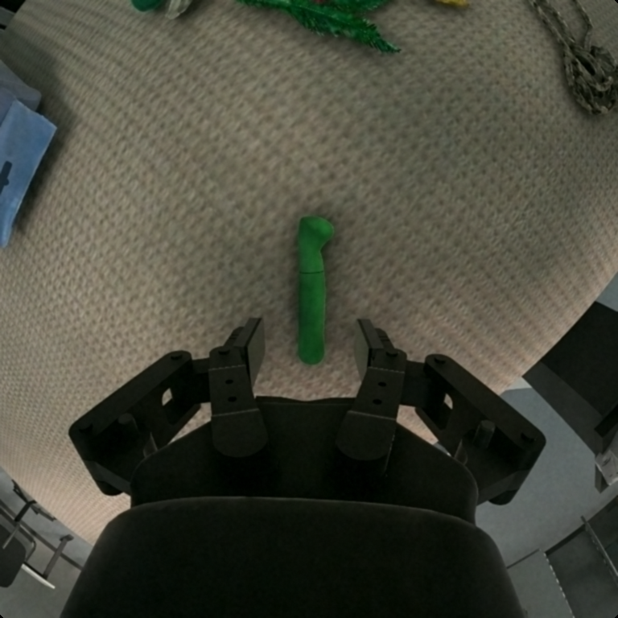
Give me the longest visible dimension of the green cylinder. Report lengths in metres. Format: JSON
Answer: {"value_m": 0.051}
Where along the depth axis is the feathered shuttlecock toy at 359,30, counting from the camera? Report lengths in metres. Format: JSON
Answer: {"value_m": 0.105}
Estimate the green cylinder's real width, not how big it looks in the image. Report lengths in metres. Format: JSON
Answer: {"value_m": 0.014}
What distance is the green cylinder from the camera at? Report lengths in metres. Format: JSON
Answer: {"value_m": 0.151}
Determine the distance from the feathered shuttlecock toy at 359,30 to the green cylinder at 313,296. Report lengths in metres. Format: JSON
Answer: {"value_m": 0.146}
